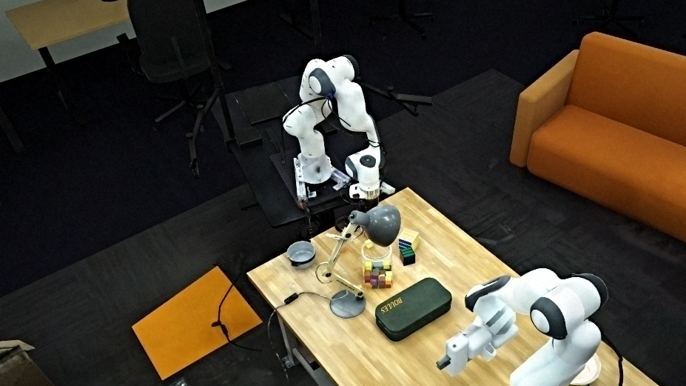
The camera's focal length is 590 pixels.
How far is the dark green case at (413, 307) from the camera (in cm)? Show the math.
Physical span ≈ 31.5 cm
Edge pixels: (379, 328), (446, 288)
Span in pixels = √((446 - 379)² + (328 - 288)²) = 78 px
Depth = focal length × physical span / span in pixels = 590 × 31.5 / 78 = 238.3 cm
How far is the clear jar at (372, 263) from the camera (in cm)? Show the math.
Physical span ≈ 12.2 cm
Edge pixels: (361, 264), (392, 263)
Span in pixels = √((392 - 361)² + (264 - 263)²) = 31 px
Depth = focal length × physical span / span in pixels = 590 × 12.2 / 31 = 232.2 cm
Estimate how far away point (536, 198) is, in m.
3.927
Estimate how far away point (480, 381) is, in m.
2.162
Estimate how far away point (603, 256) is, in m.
3.551
